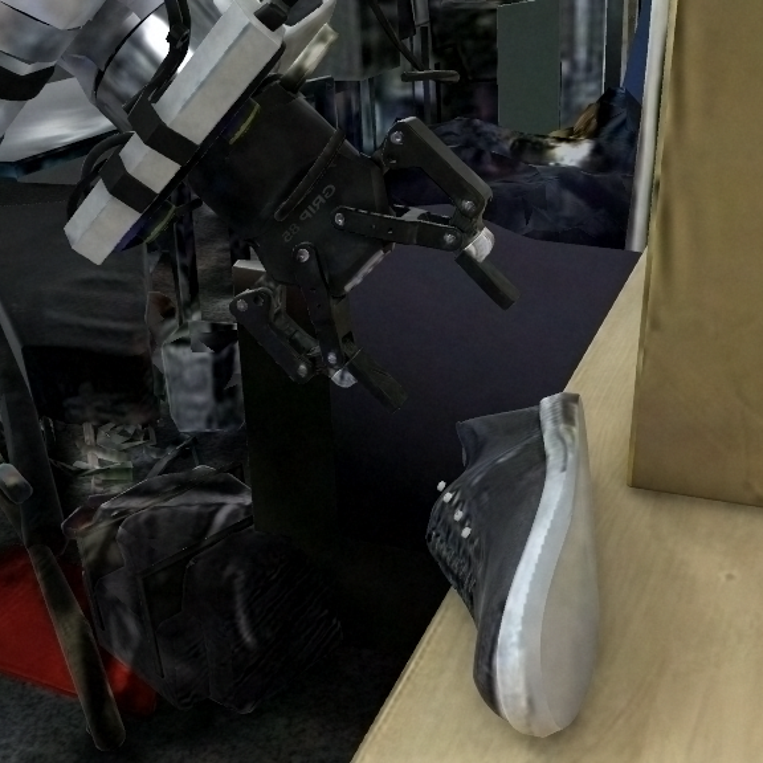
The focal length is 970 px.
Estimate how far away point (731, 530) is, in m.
0.522
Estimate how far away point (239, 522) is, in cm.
162.1
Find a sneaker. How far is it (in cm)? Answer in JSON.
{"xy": [498, 554], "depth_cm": 40.2}
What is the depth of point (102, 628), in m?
1.679
